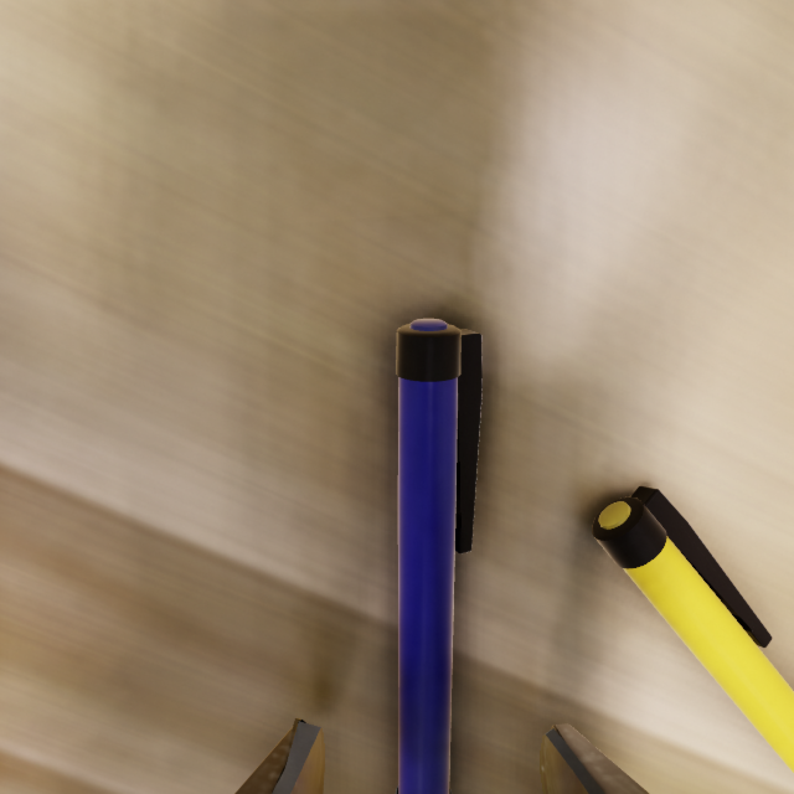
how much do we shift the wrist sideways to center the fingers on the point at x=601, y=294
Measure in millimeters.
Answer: Right: 27 millimeters
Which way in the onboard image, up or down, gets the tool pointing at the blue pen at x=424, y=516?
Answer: Up
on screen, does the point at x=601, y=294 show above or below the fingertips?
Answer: Above
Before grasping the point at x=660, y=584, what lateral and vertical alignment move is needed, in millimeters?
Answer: Right: 38 millimeters, up: 26 millimeters
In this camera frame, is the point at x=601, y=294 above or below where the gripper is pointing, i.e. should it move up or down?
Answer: Up
